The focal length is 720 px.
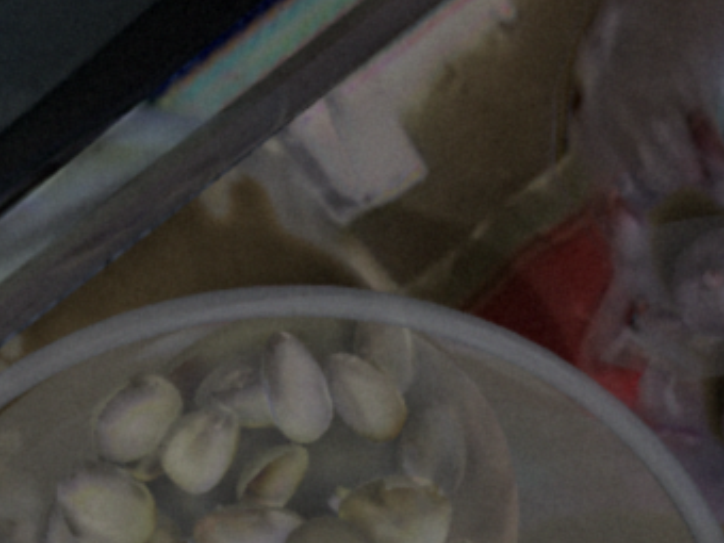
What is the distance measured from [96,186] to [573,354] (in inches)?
6.75

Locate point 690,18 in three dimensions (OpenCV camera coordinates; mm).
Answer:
(111, -86, 249)

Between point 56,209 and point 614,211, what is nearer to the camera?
point 56,209

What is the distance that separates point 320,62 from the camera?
0.645 feet

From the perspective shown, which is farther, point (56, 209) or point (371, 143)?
point (371, 143)

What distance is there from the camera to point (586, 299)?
0.818 feet

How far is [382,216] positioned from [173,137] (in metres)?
0.108

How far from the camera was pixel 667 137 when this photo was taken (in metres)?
0.250

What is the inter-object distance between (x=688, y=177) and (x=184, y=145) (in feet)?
0.591

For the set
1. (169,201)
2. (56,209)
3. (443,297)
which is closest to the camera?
(56,209)

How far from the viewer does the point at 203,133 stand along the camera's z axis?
0.152 m

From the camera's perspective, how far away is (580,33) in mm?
245

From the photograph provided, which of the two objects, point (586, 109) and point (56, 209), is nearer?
point (56, 209)

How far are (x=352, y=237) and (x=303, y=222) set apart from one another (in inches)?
0.68

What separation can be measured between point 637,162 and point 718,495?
121 mm

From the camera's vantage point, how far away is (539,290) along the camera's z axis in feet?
0.814

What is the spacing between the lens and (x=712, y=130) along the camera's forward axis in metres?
0.251

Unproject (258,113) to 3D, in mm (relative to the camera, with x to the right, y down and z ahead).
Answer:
(-29, -44, 201)

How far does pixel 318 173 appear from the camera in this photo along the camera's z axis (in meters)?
0.240

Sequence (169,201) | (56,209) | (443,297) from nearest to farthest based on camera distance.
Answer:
(56,209), (169,201), (443,297)

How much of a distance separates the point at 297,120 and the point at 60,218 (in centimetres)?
10.9

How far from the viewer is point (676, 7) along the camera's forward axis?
0.815 ft

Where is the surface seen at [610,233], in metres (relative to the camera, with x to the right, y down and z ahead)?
(0.085, -0.013, 0.249)
